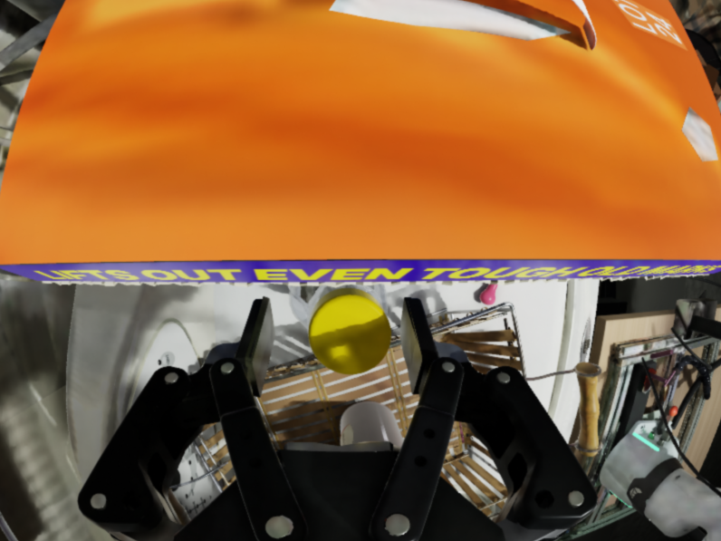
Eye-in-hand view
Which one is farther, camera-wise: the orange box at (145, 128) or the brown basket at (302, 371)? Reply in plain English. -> The brown basket is further.
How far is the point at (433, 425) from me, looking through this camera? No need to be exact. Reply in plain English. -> Roughly 0.09 m.
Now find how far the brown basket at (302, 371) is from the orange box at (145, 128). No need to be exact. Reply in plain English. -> Approximately 0.25 m.
